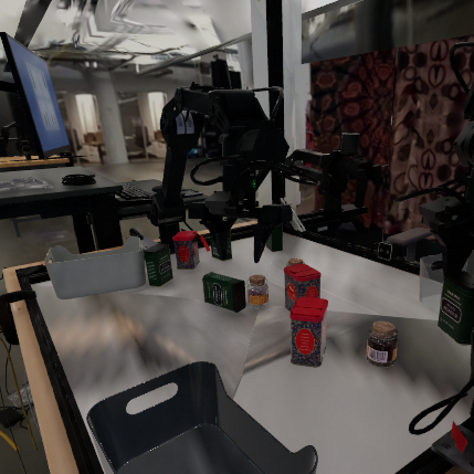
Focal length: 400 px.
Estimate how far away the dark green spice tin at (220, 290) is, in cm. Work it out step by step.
Actual span ≈ 8.8 cm
Opposite edges: (202, 286), (245, 297)
Span in the image = √((245 - 202)² + (297 - 286)²) = 44 px
Depth = focal length · actual span / span in the image = 400 · 8.8 / 44 = 80.0 cm
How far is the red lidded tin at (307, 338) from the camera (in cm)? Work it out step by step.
Actual span ≈ 10.1 cm
Opposite edges: (307, 366), (309, 297)
Span in the image = √((309 - 307)² + (366 - 297)²) = 69 px
Depth = focal length · actual span / span in the image = 400 · 10.1 / 69 = 58.6 cm
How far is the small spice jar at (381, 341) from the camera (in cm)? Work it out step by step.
Actual span ≈ 6.5 cm
Opposite edges: (380, 367), (383, 321)
Span in the image = √((383 - 380)² + (367 - 321)²) = 46 px
Depth = focal length · actual span / span in the image = 400 · 6.5 / 46 = 56.5 cm
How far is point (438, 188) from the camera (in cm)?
42.2
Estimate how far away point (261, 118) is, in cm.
64.1
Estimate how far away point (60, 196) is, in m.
1.19
